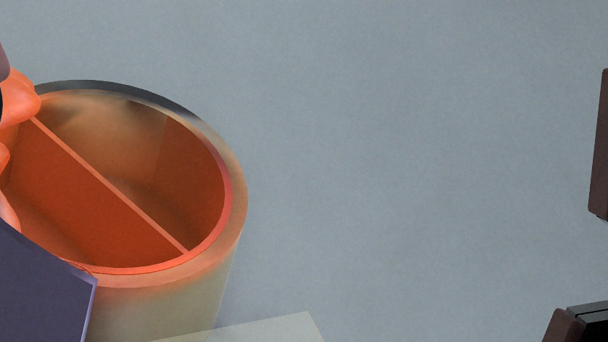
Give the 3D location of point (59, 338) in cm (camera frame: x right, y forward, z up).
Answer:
(-7.3, 61.9, -5.0)

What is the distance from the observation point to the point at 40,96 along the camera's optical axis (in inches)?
26.21

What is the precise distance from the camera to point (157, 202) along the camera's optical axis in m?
0.693

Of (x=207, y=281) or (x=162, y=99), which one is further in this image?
(x=162, y=99)

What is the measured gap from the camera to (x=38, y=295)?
24.15 inches

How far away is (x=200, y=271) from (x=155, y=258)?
0.071 ft

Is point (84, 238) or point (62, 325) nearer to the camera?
point (62, 325)

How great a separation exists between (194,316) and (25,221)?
69 mm

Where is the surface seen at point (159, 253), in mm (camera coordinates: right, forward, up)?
(-44, 641, -25)

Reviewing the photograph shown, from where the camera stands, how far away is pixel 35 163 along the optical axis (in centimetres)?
66.7

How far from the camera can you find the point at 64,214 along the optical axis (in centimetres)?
66.7

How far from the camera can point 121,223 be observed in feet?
2.126

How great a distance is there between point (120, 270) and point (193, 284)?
2.4 centimetres

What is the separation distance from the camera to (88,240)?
0.664 metres

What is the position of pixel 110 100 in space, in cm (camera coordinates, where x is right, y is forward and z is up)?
(-6.3, 67.5, 2.3)

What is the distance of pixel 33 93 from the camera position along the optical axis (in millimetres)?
655

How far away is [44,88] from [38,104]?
0.054 feet

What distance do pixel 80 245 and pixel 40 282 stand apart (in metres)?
0.060

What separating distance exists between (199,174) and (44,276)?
84 millimetres

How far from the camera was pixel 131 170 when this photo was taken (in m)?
0.694
